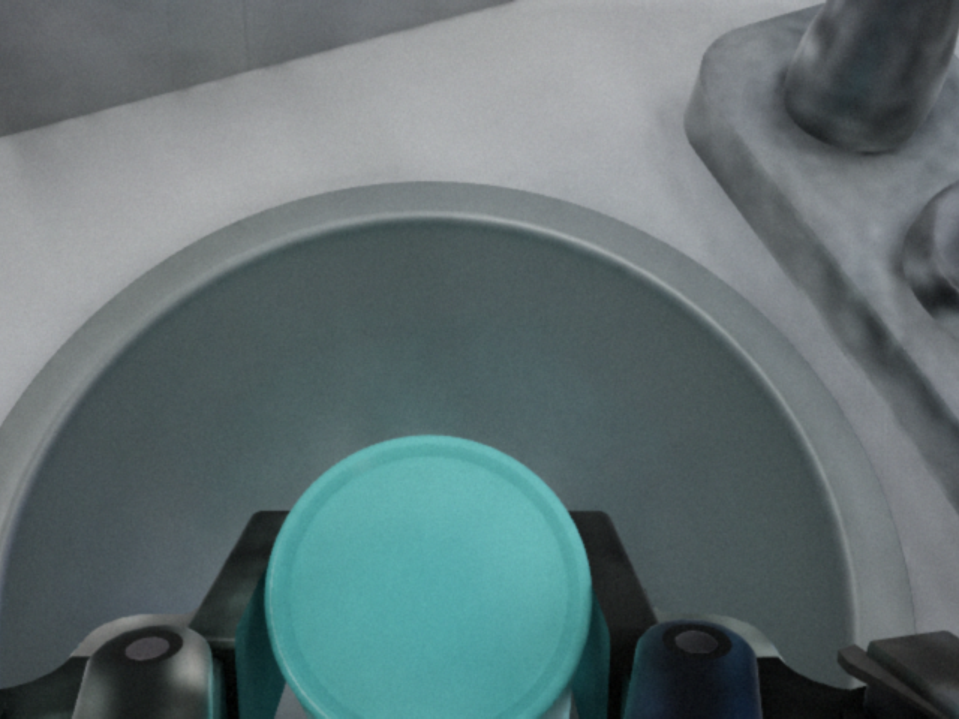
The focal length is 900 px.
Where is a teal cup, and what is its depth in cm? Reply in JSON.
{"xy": [369, 584], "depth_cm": 11.0}
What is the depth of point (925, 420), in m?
0.162
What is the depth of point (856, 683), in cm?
14.3
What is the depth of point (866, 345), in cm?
17.1
